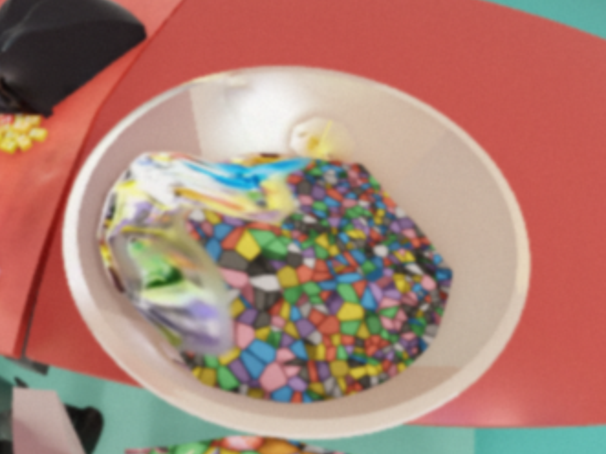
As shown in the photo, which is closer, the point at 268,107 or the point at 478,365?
the point at 478,365

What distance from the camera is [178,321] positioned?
13.35 inches

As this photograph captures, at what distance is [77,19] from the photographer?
1.792 feet

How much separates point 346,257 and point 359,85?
0.648 ft

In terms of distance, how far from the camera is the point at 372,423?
280 millimetres

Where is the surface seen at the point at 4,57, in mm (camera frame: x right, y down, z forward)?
(-384, -218, 473)

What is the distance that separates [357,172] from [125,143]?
0.799 feet

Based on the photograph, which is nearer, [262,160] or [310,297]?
[310,297]

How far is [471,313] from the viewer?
36.5 centimetres

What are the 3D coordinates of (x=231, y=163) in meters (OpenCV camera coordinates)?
(-0.074, -0.065, 0.466)

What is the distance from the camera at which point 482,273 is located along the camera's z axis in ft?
1.273

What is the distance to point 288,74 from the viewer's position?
48.1 cm

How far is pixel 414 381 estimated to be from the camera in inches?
12.73

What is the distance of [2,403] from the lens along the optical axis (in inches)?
22.12

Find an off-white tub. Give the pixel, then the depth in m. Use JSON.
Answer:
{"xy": [244, 118], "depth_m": 0.496}

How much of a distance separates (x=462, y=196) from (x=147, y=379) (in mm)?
334

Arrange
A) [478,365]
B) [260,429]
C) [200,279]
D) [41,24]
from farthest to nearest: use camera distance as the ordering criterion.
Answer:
[41,24], [200,279], [478,365], [260,429]

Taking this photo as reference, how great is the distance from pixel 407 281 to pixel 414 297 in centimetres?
1.7
